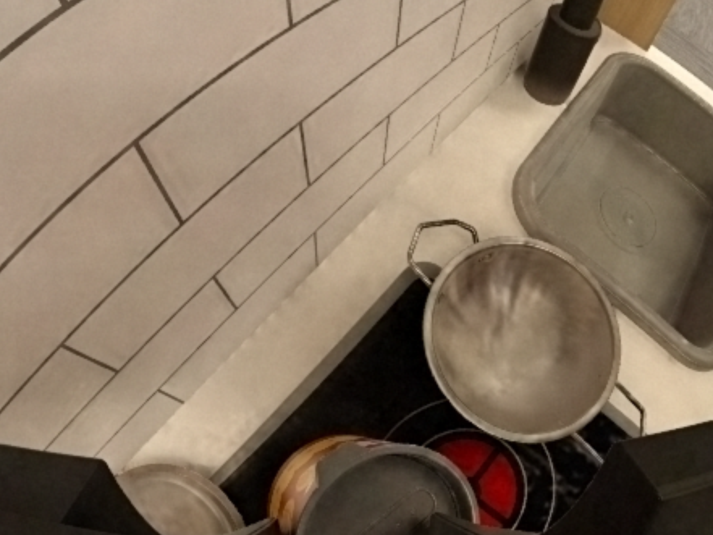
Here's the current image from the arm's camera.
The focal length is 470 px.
The camera's distance to the surface at (120,251) comes out to 11.2cm.
The camera's distance to the surface at (610,202) comes out to 34.4cm.
The camera's distance to the silver metal wok at (535,304) comes out to 22.8cm.
The camera's distance to the surface at (65,317) comes out to 10.7cm.
